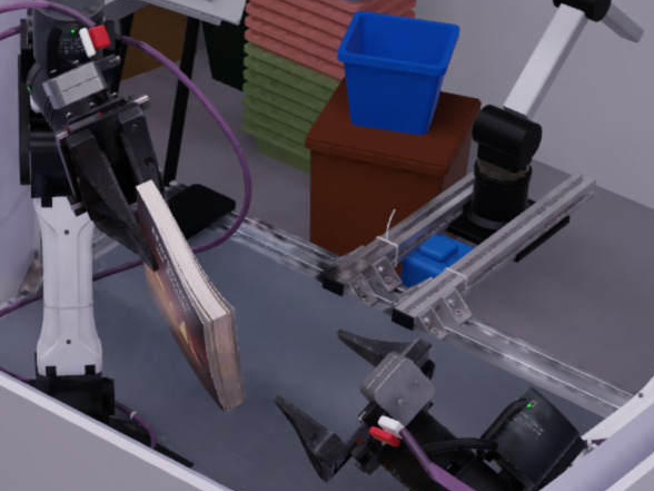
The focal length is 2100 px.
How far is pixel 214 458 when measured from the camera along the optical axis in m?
2.264

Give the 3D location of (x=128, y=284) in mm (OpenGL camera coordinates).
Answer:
(-239, -47, -2526)

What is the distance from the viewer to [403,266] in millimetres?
2640

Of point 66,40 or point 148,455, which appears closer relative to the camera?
point 148,455

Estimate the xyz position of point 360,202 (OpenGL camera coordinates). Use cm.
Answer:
(6.0, 7.6, -370.0)

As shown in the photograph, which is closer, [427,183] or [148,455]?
[148,455]

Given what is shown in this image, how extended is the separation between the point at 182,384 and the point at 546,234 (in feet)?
1.858

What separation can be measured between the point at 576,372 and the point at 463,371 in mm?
140

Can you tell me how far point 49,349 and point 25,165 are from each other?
0.199 m

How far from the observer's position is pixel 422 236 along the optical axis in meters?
2.652

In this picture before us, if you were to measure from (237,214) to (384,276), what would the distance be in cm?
23.0

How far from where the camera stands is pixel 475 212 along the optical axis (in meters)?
2.685

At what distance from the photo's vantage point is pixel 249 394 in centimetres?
235.9

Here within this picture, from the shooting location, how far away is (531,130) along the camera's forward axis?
2.609 m

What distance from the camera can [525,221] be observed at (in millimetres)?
2667

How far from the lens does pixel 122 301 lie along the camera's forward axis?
8.192ft
